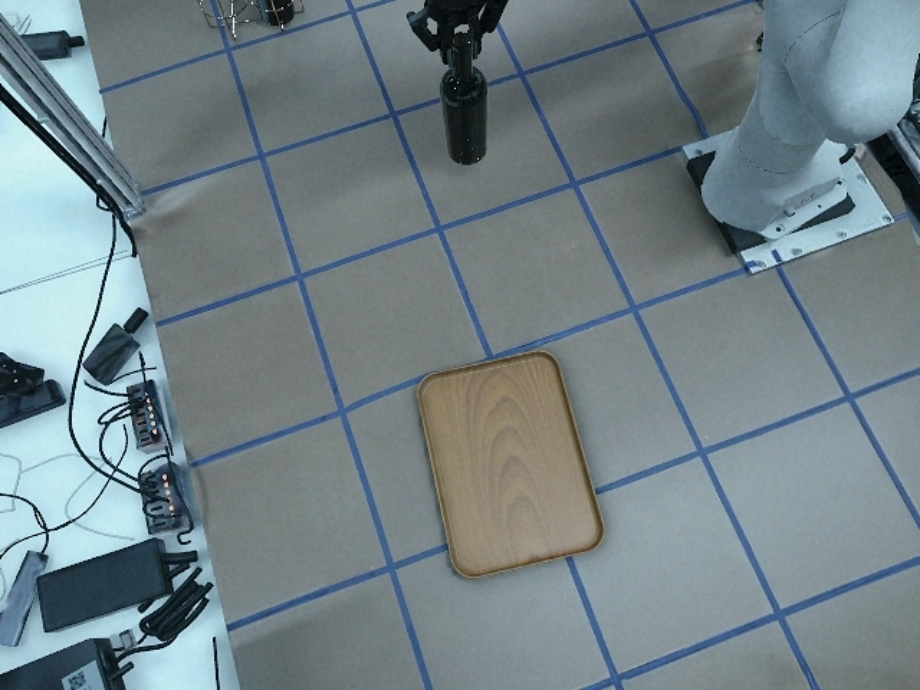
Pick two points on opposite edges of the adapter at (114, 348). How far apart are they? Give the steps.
Real span ≈ 13.6 cm
Edge pixels: (92, 376), (146, 311)
Span in pixels = sqrt((146 - 92)^2 + (376 - 311)^2) = 85 px
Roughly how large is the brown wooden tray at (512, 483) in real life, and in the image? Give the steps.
Real span ≈ 30.5 cm
Edge pixels: (488, 361), (532, 564)
Span in pixels = sqrt((532 - 488)^2 + (564 - 361)^2) = 208 px
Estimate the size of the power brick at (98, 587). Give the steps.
Real span ≈ 18.9 cm
Edge pixels: (40, 607), (166, 564)
Span in pixels = sqrt((166 - 40)^2 + (607 - 564)^2) = 133 px
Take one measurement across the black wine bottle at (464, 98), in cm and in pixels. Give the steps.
Real span ≈ 6.9 cm
Edge pixels: (439, 98), (487, 98)
Span in pixels = 487 - 439 = 48 px
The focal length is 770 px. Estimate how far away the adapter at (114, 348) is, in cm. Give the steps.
Distance = focal length * real span / span in pixels = 770 * 13.6 / 85 = 123.2 cm
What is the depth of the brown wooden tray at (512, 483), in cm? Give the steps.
Distance = focal length * real span / span in pixels = 770 * 30.5 / 208 = 112.9 cm
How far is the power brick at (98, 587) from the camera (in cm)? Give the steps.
Distance = focal length * real span / span in pixels = 770 * 18.9 / 133 = 109.4 cm
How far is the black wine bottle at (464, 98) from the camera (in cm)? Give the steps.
Distance = focal length * real span / span in pixels = 770 * 6.9 / 48 = 110.7 cm
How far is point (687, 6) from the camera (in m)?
1.395
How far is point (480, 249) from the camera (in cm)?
124.6
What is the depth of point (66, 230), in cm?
138.5
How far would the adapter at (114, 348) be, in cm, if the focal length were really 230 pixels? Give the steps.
Distance = focal length * real span / span in pixels = 230 * 13.6 / 85 = 36.8 cm
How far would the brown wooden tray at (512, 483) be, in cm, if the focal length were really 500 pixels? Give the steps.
Distance = focal length * real span / span in pixels = 500 * 30.5 / 208 = 73.3 cm
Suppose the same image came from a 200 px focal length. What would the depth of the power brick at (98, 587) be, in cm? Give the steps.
Distance = focal length * real span / span in pixels = 200 * 18.9 / 133 = 28.4 cm
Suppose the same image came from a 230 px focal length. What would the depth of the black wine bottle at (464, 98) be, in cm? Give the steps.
Distance = focal length * real span / span in pixels = 230 * 6.9 / 48 = 33.1 cm
